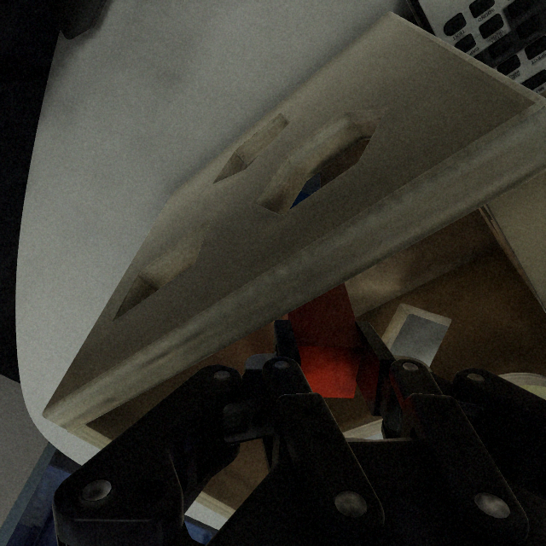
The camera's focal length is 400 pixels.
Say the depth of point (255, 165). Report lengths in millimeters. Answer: ~144 millimeters.
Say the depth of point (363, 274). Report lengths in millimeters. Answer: ~236 millimeters.
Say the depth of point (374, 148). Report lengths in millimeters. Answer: ~85 millimeters.
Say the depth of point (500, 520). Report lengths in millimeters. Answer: ~69 millimeters.
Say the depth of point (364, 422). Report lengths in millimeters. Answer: ~200 millimeters.
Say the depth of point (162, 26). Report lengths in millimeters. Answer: ~178 millimeters.
